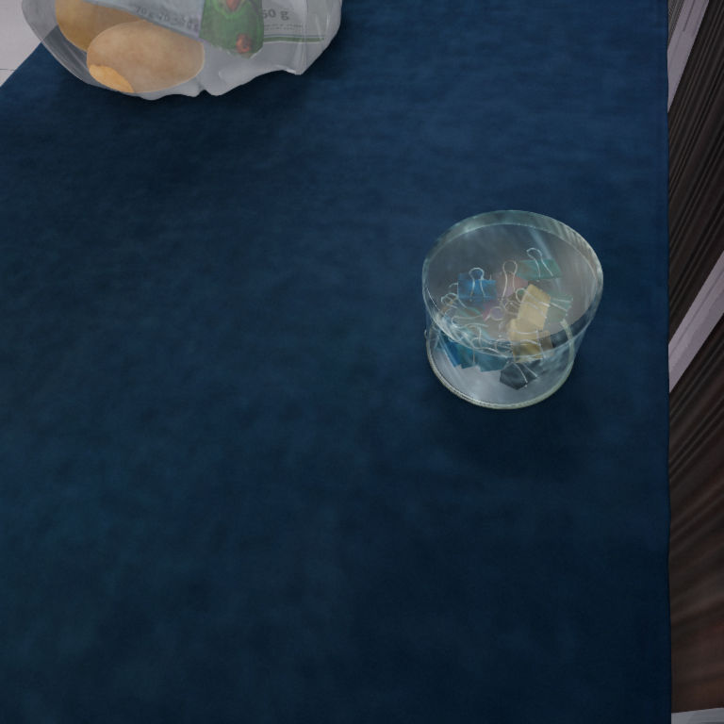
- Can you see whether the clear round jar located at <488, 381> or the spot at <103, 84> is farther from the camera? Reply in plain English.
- The spot at <103, 84> is the more distant one.
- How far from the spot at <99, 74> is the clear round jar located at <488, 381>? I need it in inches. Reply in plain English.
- Best guess: 17.4 in.
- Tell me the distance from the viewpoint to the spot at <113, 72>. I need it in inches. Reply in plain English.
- It's 20.2 in away.
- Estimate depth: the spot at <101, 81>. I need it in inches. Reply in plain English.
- About 20.9 in.
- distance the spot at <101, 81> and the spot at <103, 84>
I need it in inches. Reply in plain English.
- Somewhere around 0.3 in.
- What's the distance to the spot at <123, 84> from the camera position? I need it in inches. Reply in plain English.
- It's 20.6 in away.
